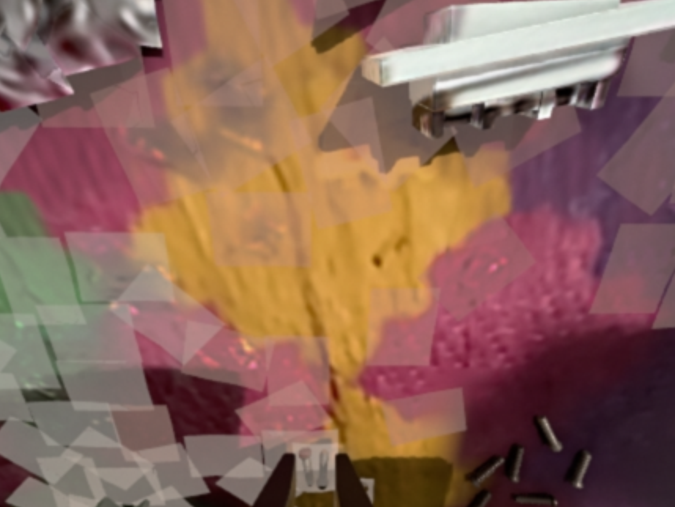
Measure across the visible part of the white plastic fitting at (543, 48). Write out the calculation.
Real span: about 2.0 cm
Edges: (535, 1), (555, 107)
Apparent span = sqrt((555 - 535)^2 + (107 - 1)^2) = 108 px
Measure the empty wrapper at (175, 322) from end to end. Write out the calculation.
Real span: about 2.8 cm
Edges: (128, 286), (203, 344)
Apparent span = sqrt((203 - 128)^2 + (344 - 286)^2) = 95 px
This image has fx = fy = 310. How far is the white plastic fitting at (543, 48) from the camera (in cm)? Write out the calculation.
Depth = focal length * real span / apparent span = 310 * 2.0 / 108 = 5.7 cm
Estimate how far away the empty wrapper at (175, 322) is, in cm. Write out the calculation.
Depth = focal length * real span / apparent span = 310 * 2.8 / 95 = 9.1 cm
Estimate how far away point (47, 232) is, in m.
0.09
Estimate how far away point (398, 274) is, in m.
0.09
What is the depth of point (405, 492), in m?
0.13
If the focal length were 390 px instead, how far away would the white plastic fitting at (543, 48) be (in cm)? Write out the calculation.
Depth = focal length * real span / apparent span = 390 * 2.0 / 108 = 7.2 cm
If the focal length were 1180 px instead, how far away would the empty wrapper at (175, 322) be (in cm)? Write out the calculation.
Depth = focal length * real span / apparent span = 1180 * 2.8 / 95 = 34.8 cm
